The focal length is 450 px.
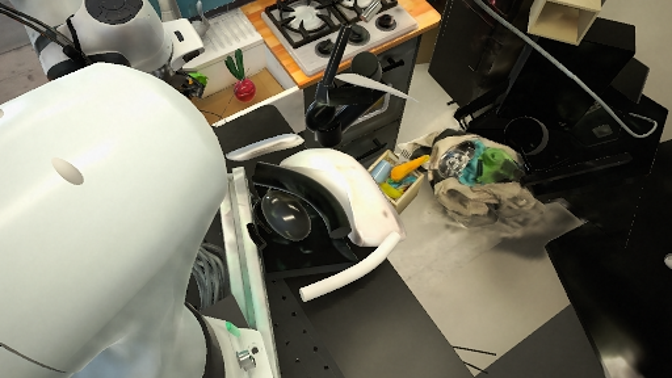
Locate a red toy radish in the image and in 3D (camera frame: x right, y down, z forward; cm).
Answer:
(243,92), at (-20.5, -21.4, 100.6)

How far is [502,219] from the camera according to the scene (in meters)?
1.43

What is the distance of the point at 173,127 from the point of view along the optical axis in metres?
0.20

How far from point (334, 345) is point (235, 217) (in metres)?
0.21

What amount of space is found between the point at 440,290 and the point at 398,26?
2.436 feet

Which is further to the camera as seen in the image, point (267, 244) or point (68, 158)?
point (267, 244)

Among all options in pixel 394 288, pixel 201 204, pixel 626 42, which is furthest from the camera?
pixel 626 42

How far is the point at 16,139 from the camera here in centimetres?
17.6

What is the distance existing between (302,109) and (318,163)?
46.9 cm

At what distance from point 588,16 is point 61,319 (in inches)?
51.89

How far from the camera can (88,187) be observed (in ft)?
0.58

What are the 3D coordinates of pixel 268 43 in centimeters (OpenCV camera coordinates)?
(-15.0, -32.2, 101.0)

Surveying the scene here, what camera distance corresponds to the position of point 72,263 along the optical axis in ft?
0.57

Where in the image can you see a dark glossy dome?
(284, 209)

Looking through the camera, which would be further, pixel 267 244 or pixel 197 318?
pixel 267 244

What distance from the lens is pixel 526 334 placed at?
1266 mm

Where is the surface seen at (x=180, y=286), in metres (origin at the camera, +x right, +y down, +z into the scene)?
(-0.082, 0.051, 0.238)

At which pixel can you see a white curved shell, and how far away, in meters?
(356,196), 0.569 meters

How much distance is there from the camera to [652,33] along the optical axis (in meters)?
1.84

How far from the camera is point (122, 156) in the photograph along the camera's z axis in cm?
18.6
